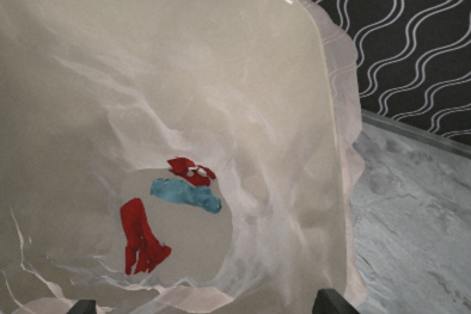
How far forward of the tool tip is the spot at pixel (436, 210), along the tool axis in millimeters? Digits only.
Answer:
253
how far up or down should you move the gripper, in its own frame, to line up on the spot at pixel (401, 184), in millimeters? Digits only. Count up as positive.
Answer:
-139
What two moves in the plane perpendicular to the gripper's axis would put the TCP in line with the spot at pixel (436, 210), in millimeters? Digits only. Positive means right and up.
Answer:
319, -166
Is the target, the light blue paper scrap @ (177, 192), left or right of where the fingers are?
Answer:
left
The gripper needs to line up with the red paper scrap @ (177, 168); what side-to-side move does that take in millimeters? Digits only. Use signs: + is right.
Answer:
-31
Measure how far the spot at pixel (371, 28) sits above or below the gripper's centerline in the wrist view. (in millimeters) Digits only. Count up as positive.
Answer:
56
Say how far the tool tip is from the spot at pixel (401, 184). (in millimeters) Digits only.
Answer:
418
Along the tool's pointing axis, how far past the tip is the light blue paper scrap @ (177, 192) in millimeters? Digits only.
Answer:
241
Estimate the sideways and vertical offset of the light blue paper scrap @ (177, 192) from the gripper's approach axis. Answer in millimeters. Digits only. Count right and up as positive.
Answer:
-31, -115
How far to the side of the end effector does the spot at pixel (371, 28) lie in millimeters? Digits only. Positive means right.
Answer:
202
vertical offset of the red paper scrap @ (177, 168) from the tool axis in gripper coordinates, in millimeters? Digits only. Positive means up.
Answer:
-95
